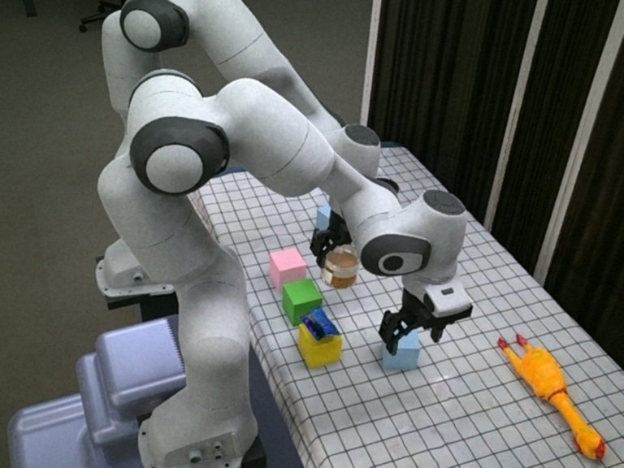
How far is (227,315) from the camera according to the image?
3.328 feet

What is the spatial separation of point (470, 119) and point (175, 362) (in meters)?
1.31

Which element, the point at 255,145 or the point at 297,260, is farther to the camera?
the point at 297,260

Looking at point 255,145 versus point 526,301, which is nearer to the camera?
point 255,145

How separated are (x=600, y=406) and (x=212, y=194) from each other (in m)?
1.13

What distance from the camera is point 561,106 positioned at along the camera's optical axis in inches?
71.03

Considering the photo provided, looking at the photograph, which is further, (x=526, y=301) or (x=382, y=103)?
(x=382, y=103)

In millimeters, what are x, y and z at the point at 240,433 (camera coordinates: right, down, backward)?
(-129, 359, -1220)

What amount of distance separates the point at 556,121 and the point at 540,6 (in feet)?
1.20

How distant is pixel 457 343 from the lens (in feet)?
5.03

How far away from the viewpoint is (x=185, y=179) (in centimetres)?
82.0

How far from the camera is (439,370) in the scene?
1.47 meters

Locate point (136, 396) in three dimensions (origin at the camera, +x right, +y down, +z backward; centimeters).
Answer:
(-35.1, 32.5, -135.1)

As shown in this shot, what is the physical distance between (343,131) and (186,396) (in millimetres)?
573

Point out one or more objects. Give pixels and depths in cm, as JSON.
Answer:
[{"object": "orange rubber chicken", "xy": [545, 381], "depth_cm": 139.9}, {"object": "pink cube", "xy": [282, 272], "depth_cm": 159.6}, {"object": "blue packet", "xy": [318, 319], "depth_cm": 143.1}]

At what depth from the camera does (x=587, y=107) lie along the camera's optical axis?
1.63m

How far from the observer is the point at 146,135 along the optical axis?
802 mm

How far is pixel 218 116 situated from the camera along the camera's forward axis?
0.86 m
